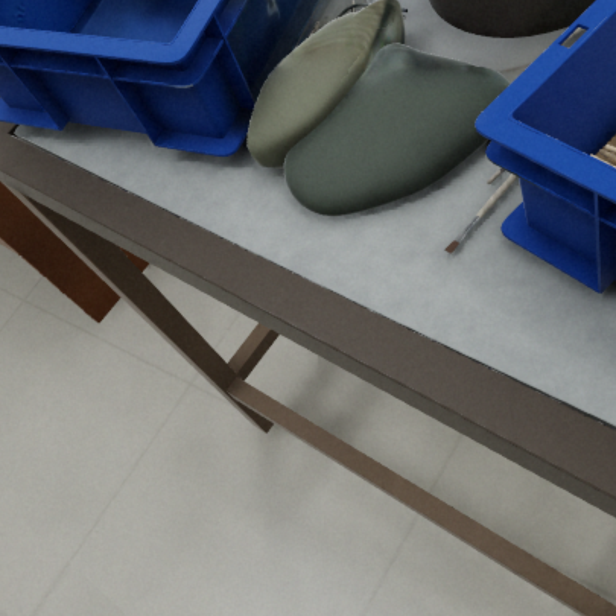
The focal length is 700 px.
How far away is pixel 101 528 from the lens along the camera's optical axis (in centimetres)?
145.2

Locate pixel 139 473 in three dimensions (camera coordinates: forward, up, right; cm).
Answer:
(149.3, -35.6, -35.5)

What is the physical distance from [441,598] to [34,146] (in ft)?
3.006

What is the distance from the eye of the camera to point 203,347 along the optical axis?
3.911 ft

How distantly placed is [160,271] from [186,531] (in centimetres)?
67.7

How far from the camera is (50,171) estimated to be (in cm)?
76.0

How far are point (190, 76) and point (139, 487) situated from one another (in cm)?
106.7

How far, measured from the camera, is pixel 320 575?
1244 mm

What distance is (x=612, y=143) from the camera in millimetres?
523

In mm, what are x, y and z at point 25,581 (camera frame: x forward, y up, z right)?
(1445, -569, -581)

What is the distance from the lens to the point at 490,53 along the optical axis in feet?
2.122

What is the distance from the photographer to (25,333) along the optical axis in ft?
5.995

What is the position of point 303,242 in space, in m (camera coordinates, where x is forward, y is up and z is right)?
(0.609, 0.053, -0.003)

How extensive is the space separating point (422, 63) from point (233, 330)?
1063 mm

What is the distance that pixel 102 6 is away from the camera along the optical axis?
0.855m

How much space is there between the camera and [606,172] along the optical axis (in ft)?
1.317

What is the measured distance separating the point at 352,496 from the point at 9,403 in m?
0.902
